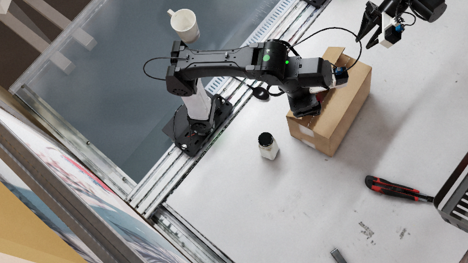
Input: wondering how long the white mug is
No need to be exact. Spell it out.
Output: twelve centimetres
